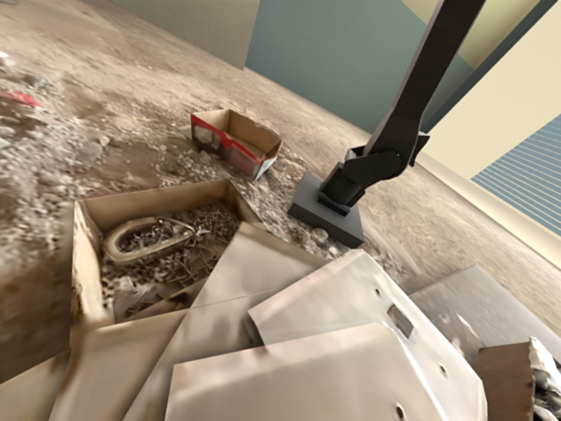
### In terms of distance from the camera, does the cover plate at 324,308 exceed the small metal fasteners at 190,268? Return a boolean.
False

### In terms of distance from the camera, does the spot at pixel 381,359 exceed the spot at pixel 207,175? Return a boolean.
False

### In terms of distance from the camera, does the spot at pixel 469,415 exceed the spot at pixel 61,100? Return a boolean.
False

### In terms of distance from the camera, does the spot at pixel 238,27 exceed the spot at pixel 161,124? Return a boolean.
True

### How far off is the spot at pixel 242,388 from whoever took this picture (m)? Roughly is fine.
0.08

